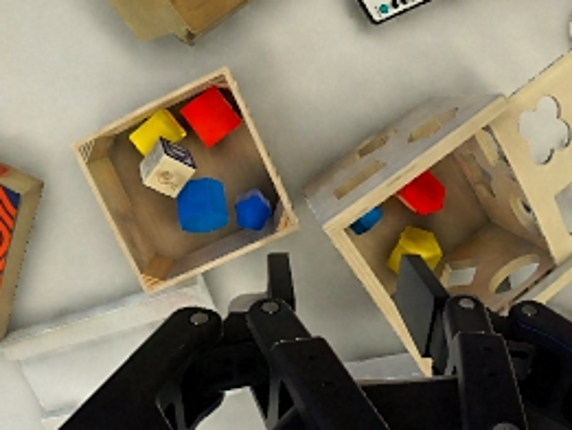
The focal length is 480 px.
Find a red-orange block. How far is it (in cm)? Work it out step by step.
Pixel: (207, 119)
Edges: (197, 97), (225, 135)
Size in the image = √((225 − 197)² + (135 − 97)²) = 47 px
Physical size ≈ 3.8 cm
Distance from the camera = focal length × physical size ÷ size in the image = 480 × 3.8 ÷ 47 = 38.8 cm
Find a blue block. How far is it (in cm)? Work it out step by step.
Pixel: (209, 196)
Edges: (202, 177), (202, 232)
Size in the image = 232 − 177 = 55 px
Physical size ≈ 4.4 cm
Distance from the camera = focal length × physical size ÷ size in the image = 480 × 4.4 ÷ 55 = 38.4 cm
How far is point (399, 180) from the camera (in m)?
0.265
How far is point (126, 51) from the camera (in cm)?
38.4
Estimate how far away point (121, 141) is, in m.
0.398
